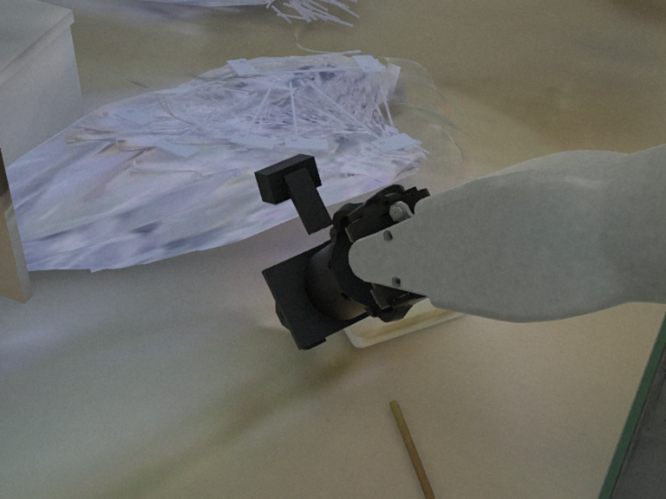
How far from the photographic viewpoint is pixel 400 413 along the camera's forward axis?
95.6 centimetres

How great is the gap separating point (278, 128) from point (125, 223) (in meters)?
0.17

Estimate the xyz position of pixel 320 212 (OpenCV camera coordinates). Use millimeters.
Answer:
(-9, -28, 910)

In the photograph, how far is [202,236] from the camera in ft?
3.50

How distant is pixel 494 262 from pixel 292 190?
0.762ft

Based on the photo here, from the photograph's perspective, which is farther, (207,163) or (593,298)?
(207,163)

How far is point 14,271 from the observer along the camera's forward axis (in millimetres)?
1033

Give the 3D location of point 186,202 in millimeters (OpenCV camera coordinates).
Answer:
(-125, -40, 1025)

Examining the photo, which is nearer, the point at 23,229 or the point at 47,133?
the point at 23,229

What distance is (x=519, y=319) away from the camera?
2.360ft

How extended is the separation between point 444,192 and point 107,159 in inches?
16.06

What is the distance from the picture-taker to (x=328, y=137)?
3.535 ft

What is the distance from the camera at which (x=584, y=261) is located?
687 millimetres

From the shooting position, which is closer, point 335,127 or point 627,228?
point 627,228

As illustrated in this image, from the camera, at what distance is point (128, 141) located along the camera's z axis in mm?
1044

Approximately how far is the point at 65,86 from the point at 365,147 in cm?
31.0

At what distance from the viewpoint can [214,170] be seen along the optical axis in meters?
1.02
